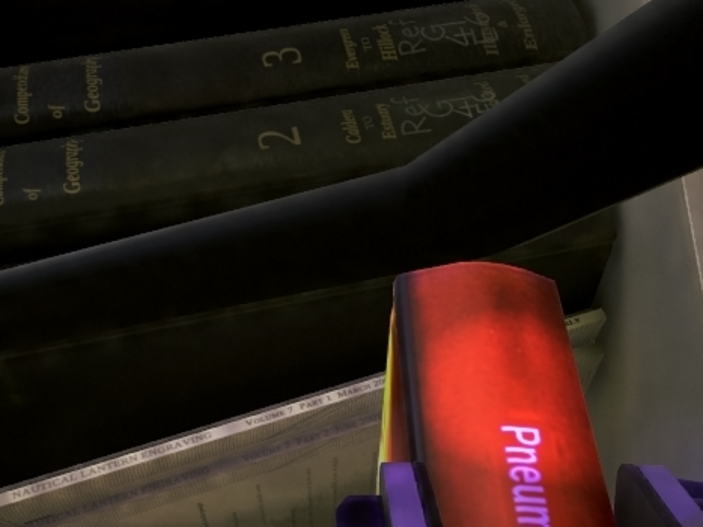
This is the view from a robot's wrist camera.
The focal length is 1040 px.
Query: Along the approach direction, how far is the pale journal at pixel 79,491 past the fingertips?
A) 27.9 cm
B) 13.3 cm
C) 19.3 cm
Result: C)
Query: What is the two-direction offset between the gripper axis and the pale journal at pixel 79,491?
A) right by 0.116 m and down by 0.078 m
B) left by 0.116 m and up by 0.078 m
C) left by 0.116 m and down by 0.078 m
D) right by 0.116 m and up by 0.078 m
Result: C)
